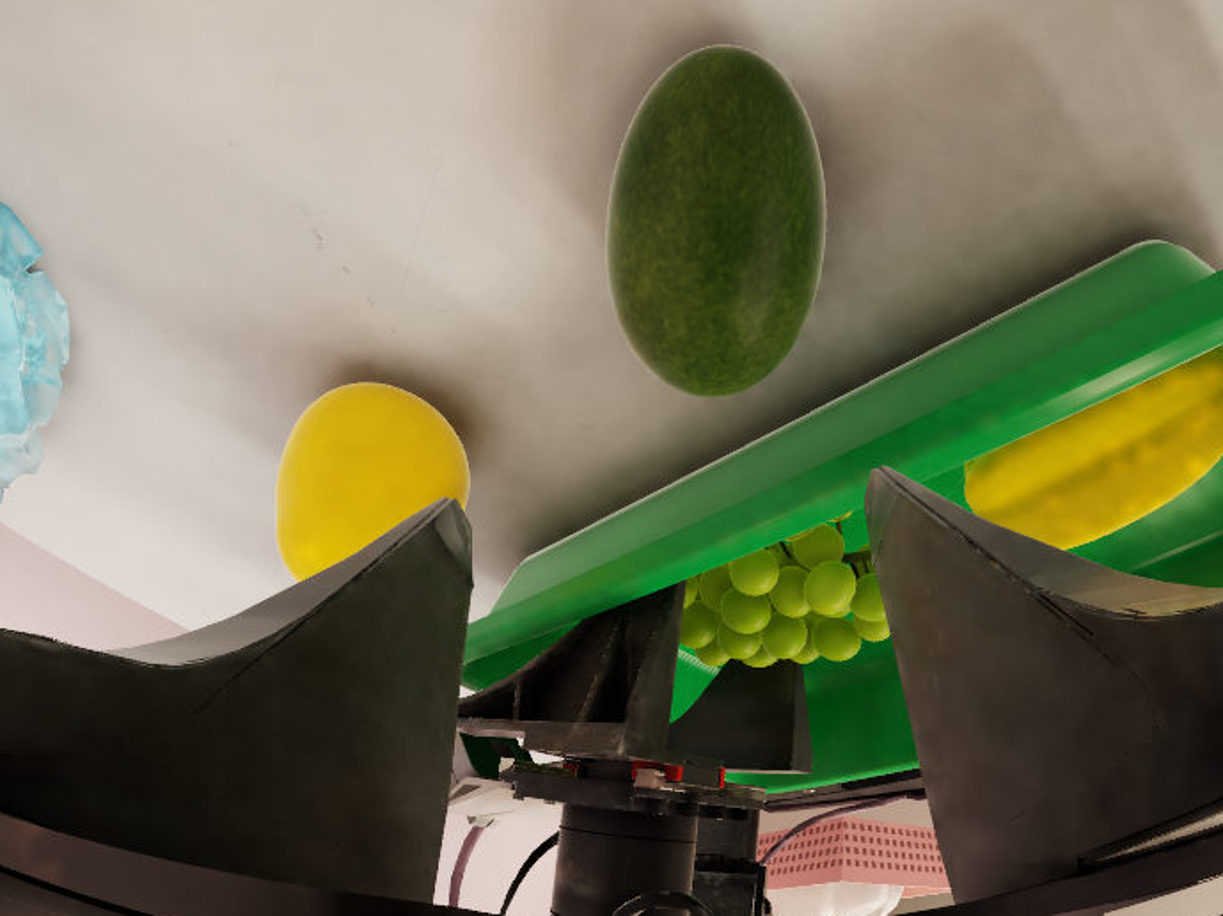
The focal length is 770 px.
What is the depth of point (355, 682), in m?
0.096
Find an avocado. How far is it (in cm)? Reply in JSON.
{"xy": [693, 181], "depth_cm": 15.6}
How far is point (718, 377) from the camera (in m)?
0.195
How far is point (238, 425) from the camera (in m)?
0.321
